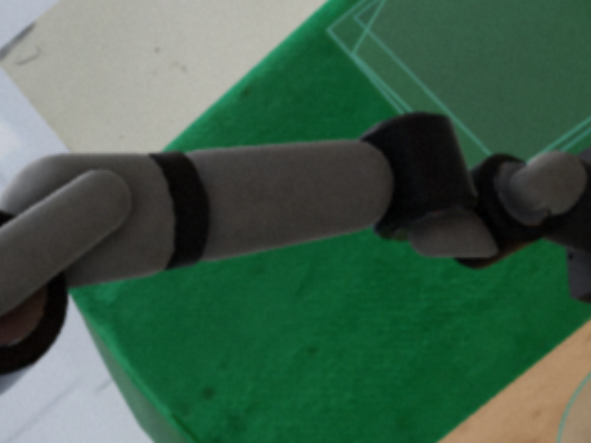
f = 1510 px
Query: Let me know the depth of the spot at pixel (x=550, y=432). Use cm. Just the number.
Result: 105.5
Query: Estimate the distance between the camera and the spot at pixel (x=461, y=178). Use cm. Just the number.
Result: 87.2
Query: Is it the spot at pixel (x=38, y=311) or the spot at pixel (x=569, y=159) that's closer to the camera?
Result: spot at pixel (x=38, y=311)
